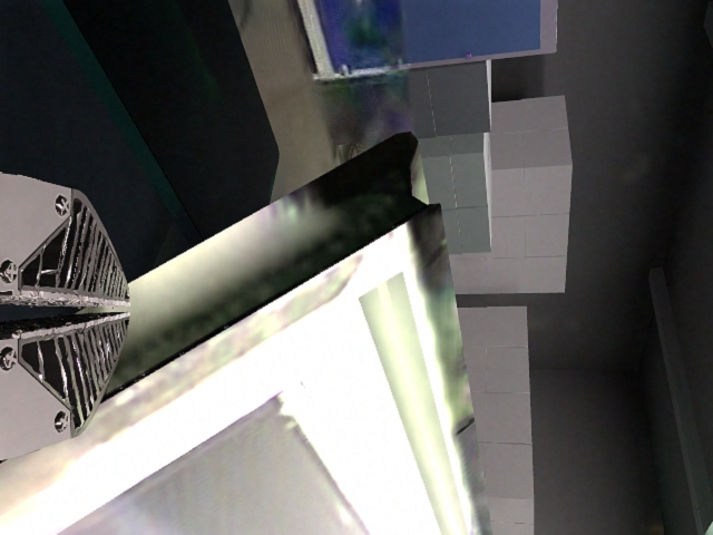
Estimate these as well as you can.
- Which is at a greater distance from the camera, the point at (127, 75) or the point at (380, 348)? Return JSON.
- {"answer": "point at (127, 75)"}
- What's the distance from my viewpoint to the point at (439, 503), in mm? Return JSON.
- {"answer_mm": 400}
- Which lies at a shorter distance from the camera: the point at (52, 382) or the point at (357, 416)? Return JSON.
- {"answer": "point at (52, 382)"}
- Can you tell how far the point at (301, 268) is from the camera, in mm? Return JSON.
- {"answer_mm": 208}
